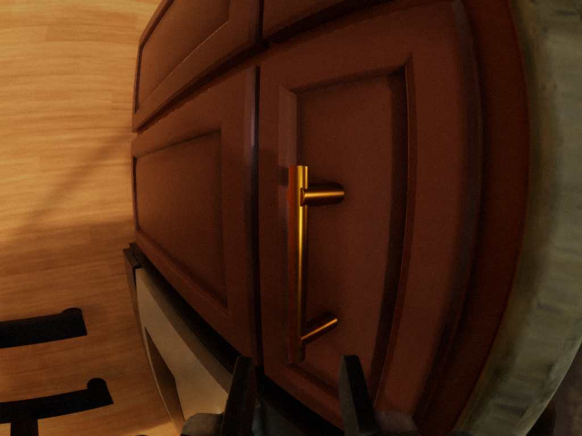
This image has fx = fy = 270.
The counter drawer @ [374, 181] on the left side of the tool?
no
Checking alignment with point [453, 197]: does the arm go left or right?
Right!
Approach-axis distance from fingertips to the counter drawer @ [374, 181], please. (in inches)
Roughly 2 inches ahead of the tips.
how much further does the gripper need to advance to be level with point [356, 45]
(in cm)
Something like 7 centimeters.
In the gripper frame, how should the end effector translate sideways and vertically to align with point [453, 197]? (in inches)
Go 3 inches to the right and 3 inches up.
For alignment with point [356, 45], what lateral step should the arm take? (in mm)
From here, 32 millimeters to the right.
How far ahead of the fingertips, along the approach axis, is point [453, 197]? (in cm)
Around 2 centimeters to go.
